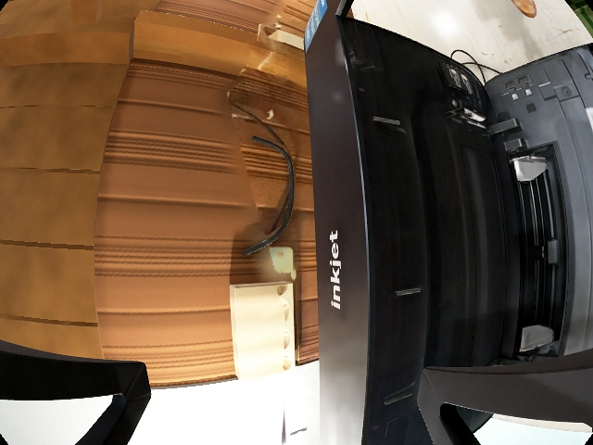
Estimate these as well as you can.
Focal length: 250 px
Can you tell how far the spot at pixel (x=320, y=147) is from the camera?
13.2 cm

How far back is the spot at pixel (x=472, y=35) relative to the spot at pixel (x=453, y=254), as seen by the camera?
11.3 cm

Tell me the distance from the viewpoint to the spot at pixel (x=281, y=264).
39.2 cm

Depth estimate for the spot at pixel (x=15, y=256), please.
17.5 cm

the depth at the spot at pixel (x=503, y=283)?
20.8 cm

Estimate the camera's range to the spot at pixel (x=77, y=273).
22.8 cm

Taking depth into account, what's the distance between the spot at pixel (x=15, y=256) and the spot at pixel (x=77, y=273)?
10.7 cm

